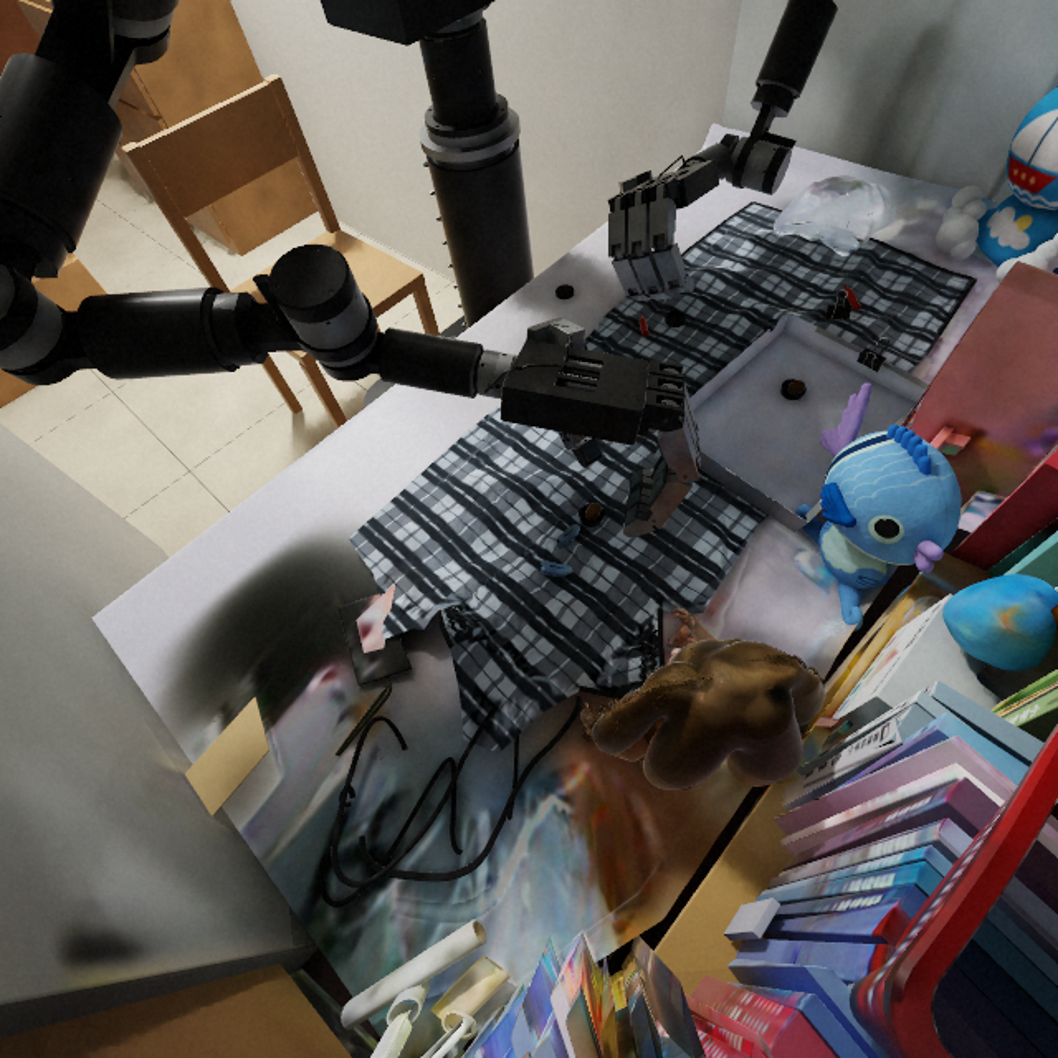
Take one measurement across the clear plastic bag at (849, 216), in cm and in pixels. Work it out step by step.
Actual span ≈ 15.5 cm
Edges: (797, 198), (883, 228)
Span in the image = √((883 − 797)² + (228 − 198)²) = 91 px
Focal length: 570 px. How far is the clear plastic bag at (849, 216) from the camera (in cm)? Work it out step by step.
Distance from the camera = focal length × actual span / span in the image = 570 × 15.5 / 91 = 97.1 cm
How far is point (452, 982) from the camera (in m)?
0.51
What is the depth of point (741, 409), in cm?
80.8
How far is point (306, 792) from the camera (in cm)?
60.5
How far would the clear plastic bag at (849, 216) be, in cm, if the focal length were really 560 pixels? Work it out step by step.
Distance from the camera = focal length × actual span / span in the image = 560 × 15.5 / 91 = 95.4 cm
